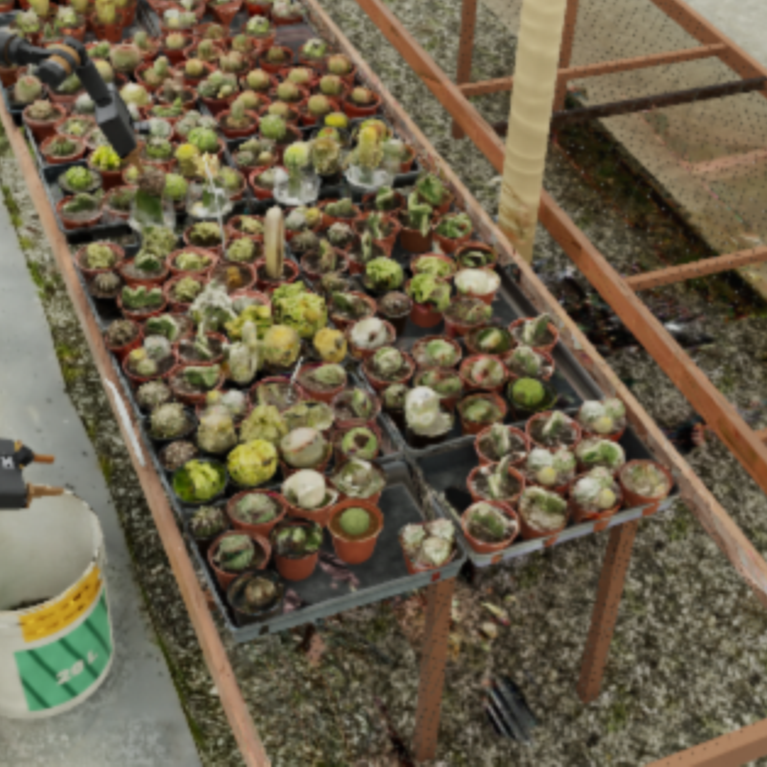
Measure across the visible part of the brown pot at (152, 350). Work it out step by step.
Actual size ~ 9.8 cm
Edge pixels: (127, 374), (173, 351)
Size in pixels = sqrt((173 - 127)**2 + (374 - 351)**2) = 51 px
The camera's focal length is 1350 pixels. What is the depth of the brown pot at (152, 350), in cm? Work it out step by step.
Depth = focal length * actual size / size in pixels = 1350 * 9.8 / 51 = 259.4 cm
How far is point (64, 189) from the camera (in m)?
2.980
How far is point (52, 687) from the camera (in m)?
2.749
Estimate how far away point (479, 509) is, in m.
2.285
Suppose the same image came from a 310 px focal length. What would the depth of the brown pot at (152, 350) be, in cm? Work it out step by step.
Depth = focal length * actual size / size in pixels = 310 * 9.8 / 51 = 59.6 cm
